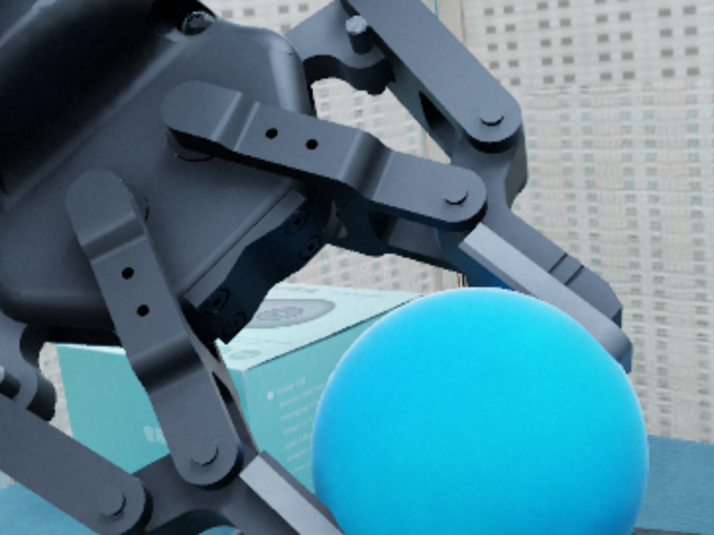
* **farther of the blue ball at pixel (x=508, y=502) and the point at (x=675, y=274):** The point at (x=675, y=274)
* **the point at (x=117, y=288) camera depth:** 22.4 centimetres
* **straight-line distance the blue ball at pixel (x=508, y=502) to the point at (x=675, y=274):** 83.5 centimetres
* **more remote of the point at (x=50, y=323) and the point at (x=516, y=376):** The point at (x=50, y=323)
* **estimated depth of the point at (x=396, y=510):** 19.0 centimetres
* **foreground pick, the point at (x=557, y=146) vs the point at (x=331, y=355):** The point at (x=331, y=355)
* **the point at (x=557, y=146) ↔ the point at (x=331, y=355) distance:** 45.5 centimetres
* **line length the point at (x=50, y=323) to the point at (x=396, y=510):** 8.8 centimetres
